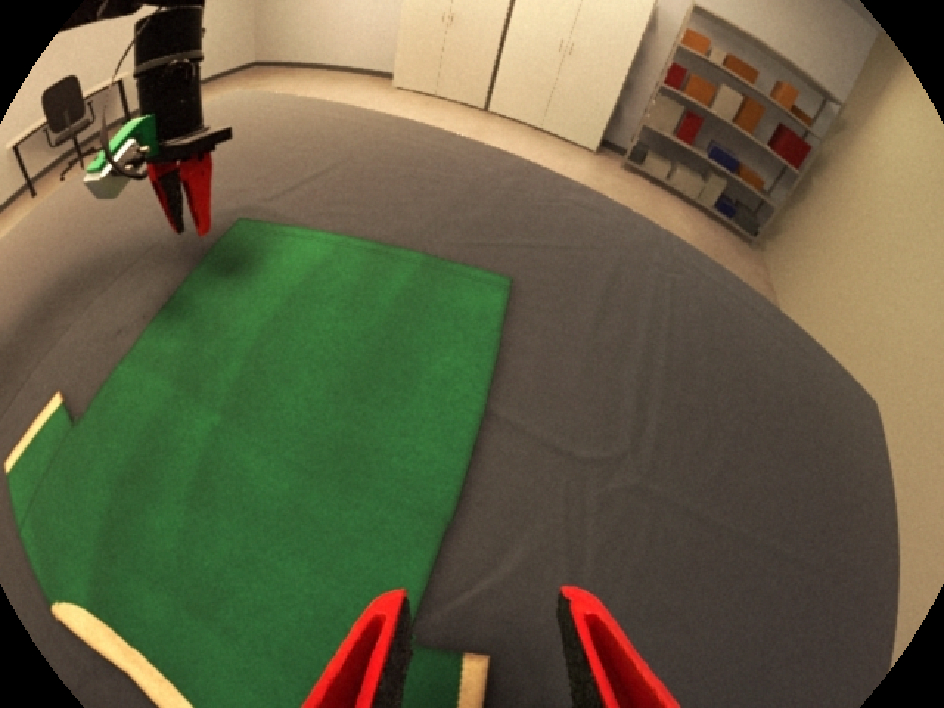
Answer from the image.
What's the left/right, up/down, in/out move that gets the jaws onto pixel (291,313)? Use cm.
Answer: Left: 15.3 cm, up: 6.7 cm, forward: 20.8 cm.
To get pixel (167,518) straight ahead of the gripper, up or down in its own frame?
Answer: Down.
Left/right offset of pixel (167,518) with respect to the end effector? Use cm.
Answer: Left: 20.6 cm.
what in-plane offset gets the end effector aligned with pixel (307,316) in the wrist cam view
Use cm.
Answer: Left: 13.8 cm, up: 6.4 cm.
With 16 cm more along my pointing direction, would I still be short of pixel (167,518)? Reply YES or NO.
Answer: NO.
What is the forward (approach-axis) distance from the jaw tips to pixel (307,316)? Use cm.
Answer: ~20.9 cm.
